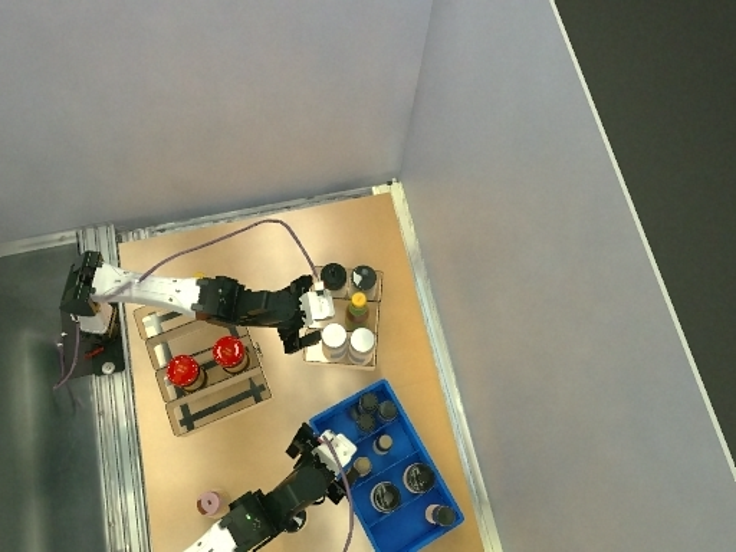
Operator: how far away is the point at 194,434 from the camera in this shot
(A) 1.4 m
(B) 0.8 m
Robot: (A)
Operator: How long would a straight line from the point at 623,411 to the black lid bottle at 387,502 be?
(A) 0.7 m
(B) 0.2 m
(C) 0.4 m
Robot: (A)
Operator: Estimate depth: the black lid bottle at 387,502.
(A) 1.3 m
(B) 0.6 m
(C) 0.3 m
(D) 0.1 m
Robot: (A)
